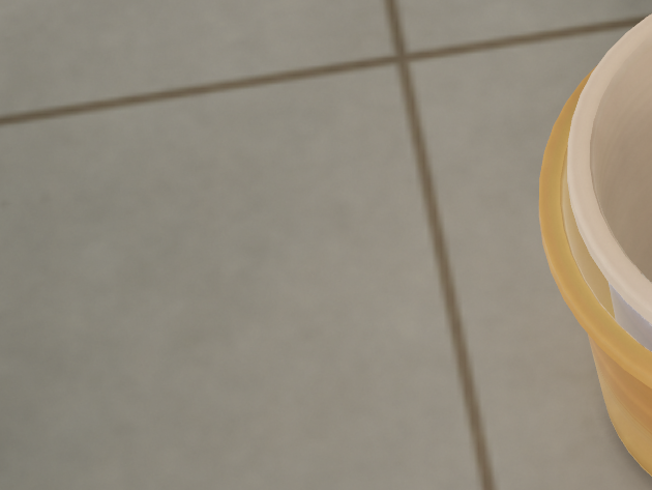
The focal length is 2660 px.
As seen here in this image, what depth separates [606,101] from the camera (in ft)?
5.37

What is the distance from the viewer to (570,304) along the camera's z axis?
1.61m

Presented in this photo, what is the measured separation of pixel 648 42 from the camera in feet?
5.43

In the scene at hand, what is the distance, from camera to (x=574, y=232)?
1700mm

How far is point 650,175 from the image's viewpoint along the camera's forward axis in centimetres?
174.7

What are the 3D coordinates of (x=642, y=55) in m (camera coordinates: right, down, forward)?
(0.197, -0.118, 1.657)

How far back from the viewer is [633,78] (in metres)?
1.66

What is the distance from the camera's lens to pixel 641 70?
65.59 inches

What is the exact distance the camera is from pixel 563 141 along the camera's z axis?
5.480 ft

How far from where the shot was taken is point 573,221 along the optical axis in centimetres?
169.6
